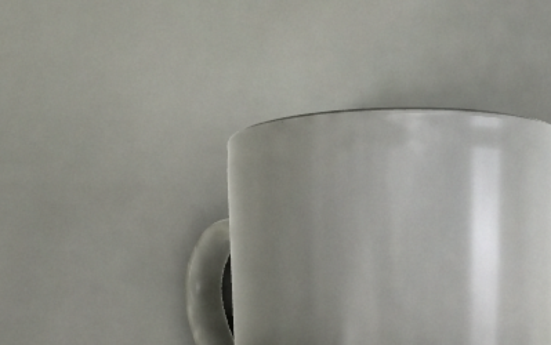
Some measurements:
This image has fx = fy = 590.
<question>please estimate depth for the spot at [145, 115]
Give it in cm.</question>
<answer>approximately 23.3 cm</answer>
<question>From where the camera sits, does the white cup at [423, 290] lie nearer than the spot at [321, 36]? Yes or no?</question>
<answer>yes</answer>
<question>Estimate how far from the lens the spot at [242, 196] is. Give it in cm.</question>
<answer>approximately 13.6 cm</answer>
<question>For this image, determine the depth of the spot at [437, 126]. Give it in cm.</question>
<answer>approximately 11.4 cm</answer>
<question>Guess how far the spot at [358, 329] is from the lens. Give it in cm.</question>
<answer>approximately 11.4 cm</answer>
<question>Is the distance from the camera to the spot at [461, 224] greater than the distance to the spot at [160, 210]? Yes or no?</question>
<answer>no</answer>
